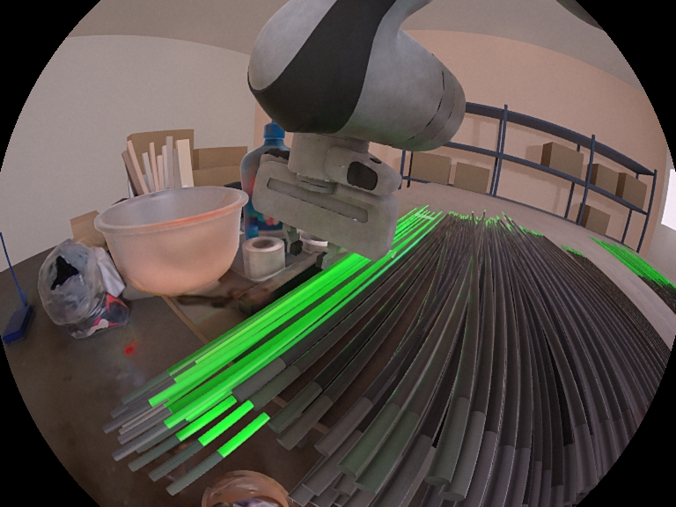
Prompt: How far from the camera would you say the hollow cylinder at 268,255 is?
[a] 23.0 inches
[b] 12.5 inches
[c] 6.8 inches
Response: [b]

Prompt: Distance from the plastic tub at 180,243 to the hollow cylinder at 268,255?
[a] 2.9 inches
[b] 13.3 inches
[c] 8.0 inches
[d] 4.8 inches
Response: [d]

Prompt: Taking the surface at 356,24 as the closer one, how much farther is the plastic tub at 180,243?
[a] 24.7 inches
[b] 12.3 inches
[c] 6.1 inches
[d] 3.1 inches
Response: [c]

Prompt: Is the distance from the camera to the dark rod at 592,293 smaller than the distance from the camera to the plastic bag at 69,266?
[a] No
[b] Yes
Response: [b]

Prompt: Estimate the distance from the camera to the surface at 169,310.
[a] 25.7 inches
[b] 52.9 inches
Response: [b]

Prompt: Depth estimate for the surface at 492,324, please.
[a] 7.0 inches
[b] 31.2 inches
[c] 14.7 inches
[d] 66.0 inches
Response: [a]

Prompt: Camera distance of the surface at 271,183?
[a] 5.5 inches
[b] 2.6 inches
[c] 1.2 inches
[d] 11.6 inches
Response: [d]

